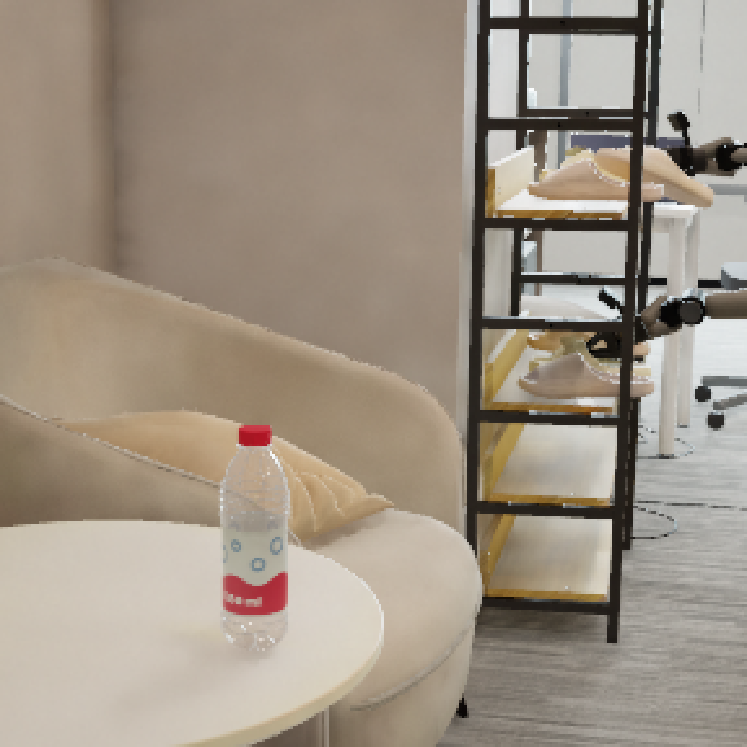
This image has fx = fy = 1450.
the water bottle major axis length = 0.7 ft
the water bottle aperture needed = 0.2 ft
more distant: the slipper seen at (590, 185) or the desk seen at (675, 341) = The desk
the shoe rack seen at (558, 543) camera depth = 10.3 ft
